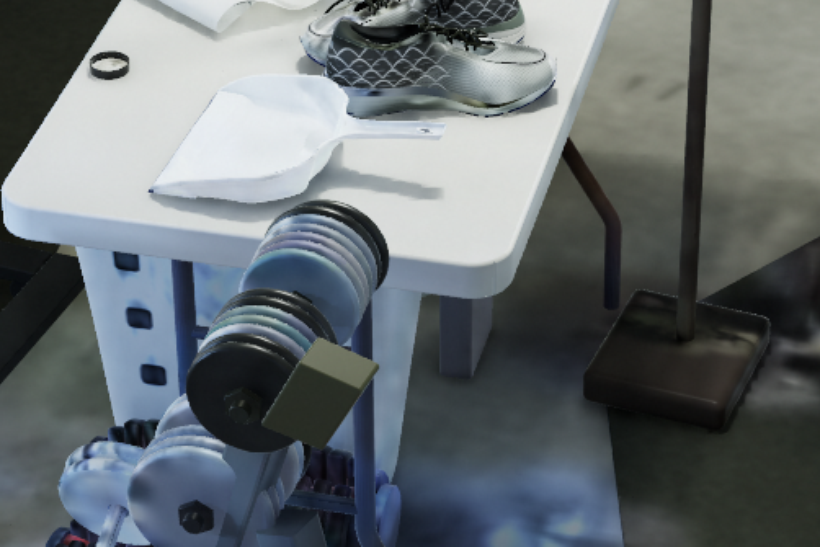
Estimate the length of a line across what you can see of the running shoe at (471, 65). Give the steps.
True size ~ 28.0 cm
Edges: (325, 64), (556, 67)
Size in the image = sqrt((556 - 325)**2 + (67 - 64)**2) = 231 px
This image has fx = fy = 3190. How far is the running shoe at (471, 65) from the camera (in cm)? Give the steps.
Distance from the camera = focal length * true size / size in the image = 3190 * 28.0 / 231 = 386.7 cm
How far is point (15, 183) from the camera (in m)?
3.74
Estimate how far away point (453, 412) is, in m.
4.76
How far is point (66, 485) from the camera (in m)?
3.81
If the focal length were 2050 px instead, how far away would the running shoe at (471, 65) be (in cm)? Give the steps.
Distance from the camera = focal length * true size / size in the image = 2050 * 28.0 / 231 = 248.5 cm
